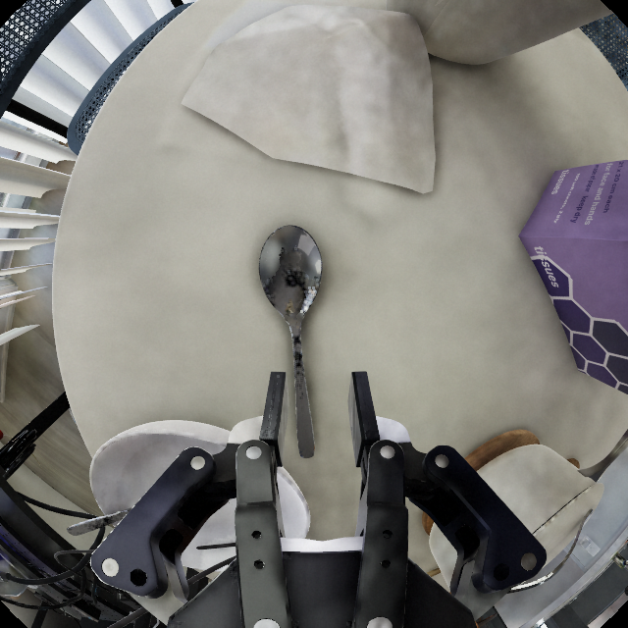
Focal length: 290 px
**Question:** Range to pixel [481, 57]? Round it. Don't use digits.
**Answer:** Fifteen centimetres

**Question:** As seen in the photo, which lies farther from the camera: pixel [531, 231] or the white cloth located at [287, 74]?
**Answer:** Pixel [531, 231]

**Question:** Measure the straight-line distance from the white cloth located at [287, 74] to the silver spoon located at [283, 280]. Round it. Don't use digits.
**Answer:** Fourteen centimetres

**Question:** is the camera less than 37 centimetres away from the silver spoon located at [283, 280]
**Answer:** Yes

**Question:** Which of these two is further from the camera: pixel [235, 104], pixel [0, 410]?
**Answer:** Pixel [0, 410]

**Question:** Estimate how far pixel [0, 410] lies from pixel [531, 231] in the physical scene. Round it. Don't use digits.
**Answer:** Two hundred fourteen centimetres

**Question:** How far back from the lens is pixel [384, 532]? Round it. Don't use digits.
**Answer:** Six centimetres

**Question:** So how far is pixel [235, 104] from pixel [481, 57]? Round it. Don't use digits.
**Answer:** Twenty-one centimetres

